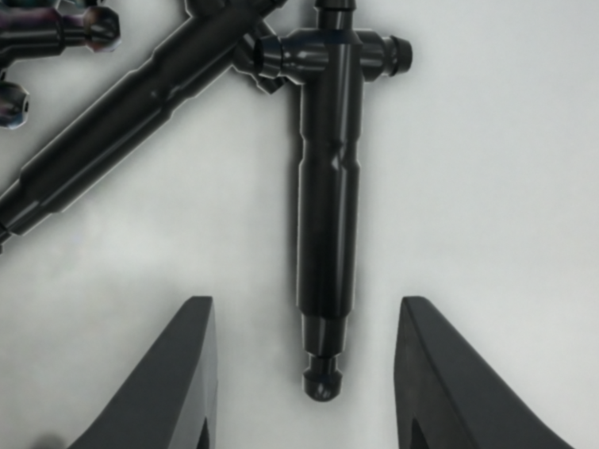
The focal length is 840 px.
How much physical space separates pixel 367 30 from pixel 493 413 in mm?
56

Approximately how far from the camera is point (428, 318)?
0.316 feet

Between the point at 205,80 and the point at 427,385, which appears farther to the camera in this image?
the point at 205,80

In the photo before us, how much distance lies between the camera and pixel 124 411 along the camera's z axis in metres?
0.075

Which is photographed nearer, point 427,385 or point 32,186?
point 427,385

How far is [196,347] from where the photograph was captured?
88mm

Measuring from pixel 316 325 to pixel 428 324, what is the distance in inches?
1.05

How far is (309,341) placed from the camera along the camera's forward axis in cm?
12.0

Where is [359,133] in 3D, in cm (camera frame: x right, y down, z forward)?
(0.8, -1.2, 11.2)

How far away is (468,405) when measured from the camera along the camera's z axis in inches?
3.01

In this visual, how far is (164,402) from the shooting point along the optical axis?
0.076 meters

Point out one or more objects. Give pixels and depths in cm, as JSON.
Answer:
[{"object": "loose black connector", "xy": [330, 231], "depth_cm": 11.3}]

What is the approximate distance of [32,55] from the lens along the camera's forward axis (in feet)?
0.338

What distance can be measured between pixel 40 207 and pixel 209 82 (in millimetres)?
29

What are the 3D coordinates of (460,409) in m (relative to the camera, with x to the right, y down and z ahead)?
(0.014, 0.017, 0.076)

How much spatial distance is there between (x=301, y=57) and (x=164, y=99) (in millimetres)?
19

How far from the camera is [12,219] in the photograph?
0.375 ft
